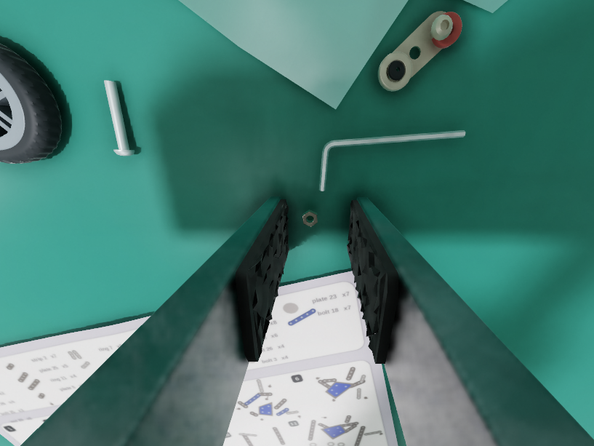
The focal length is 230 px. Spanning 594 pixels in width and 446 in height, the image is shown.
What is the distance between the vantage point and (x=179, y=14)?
0.074 metres

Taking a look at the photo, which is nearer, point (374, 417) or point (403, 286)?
point (403, 286)

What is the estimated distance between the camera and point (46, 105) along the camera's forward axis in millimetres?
81

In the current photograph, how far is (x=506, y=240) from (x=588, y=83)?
0.182ft

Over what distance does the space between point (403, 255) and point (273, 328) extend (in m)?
0.084

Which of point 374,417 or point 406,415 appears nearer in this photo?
point 406,415

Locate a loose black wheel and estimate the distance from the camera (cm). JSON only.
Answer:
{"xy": [1, 126], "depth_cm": 8.3}

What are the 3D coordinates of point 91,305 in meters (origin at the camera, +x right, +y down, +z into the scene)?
(-0.093, 0.039, 0.117)

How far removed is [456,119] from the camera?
0.073 m

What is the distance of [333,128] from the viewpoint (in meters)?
0.079

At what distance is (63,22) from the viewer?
78mm

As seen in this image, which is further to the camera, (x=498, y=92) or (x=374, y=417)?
(x=374, y=417)

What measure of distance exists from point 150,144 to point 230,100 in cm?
3.3

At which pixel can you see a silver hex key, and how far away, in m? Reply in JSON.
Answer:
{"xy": [411, 137], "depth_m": 0.075}

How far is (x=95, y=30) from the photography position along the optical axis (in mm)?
78

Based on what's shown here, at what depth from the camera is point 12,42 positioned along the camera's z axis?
8.2cm

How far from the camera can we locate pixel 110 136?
88 millimetres

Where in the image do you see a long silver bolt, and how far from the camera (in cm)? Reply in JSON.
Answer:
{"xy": [113, 103], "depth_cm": 8.1}

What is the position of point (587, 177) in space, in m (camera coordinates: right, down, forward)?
(0.106, -0.017, 0.074)

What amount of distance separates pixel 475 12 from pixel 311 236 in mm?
86
